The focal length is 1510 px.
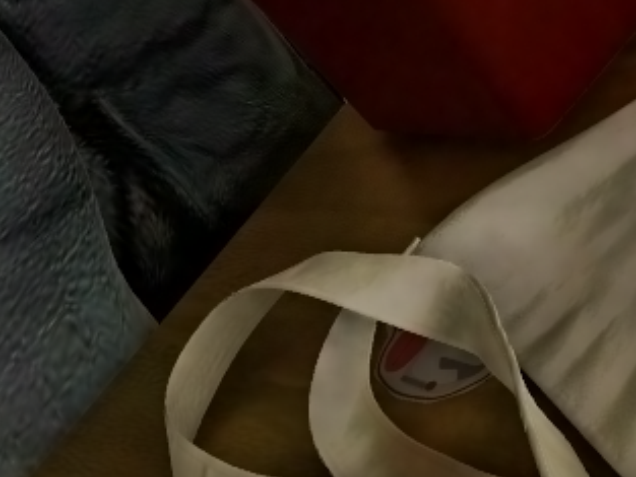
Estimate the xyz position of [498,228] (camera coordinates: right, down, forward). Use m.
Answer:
(0.057, -0.003, 0.476)

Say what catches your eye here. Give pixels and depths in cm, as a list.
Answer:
- red tub (529, 7): 51.6 cm

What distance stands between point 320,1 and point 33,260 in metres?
0.15

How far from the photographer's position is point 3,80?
0.58 m

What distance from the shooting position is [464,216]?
1.593ft

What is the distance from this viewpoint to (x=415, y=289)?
1.511ft

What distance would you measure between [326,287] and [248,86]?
0.27 m

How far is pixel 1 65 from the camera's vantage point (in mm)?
581

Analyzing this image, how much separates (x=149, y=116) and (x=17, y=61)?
4.90 inches

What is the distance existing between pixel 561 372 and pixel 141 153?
0.33m

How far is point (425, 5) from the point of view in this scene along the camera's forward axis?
1.640 feet

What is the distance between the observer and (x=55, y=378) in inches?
23.20

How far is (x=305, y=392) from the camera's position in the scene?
50.3 cm

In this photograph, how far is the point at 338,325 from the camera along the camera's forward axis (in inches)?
18.99

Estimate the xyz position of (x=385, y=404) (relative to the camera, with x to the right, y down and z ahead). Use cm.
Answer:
(2.1, 5.1, 47.2)
